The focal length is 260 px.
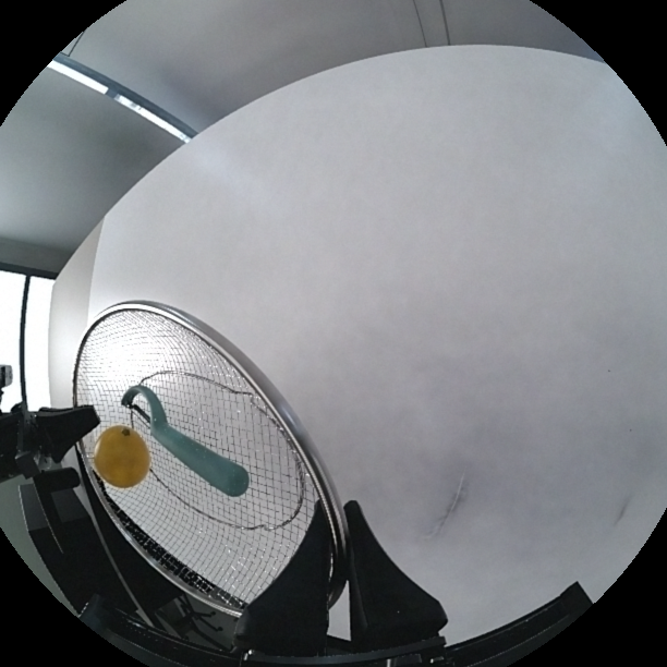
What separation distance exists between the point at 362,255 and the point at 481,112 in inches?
7.42

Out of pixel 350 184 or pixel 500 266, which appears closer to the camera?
pixel 500 266

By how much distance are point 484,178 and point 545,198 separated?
5.3 cm

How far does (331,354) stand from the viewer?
0.20m

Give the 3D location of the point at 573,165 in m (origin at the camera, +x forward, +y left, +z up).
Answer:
(0.125, -0.207, 0.141)

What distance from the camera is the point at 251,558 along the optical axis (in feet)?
0.75

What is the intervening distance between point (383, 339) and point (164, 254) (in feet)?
1.04

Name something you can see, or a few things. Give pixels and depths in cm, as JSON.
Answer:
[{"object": "silver wire mesh basket", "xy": [319, 475], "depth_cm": 7.7}, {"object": "teal green peeler", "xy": [208, 462], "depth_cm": 14.4}, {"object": "yellow lemon", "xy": [124, 444], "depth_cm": 16.1}]

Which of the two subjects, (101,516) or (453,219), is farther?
(101,516)

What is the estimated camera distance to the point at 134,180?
2.717ft

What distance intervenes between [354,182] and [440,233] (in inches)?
3.44

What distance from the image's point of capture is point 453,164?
16.9 centimetres

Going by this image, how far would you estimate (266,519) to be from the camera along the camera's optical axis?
22.0 cm

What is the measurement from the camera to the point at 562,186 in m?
0.13

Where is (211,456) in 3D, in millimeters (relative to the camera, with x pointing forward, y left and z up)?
(148, 79, -81)

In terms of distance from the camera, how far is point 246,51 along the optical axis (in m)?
0.39

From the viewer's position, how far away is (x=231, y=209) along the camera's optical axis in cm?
25.6

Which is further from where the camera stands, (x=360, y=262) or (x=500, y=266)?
(x=360, y=262)
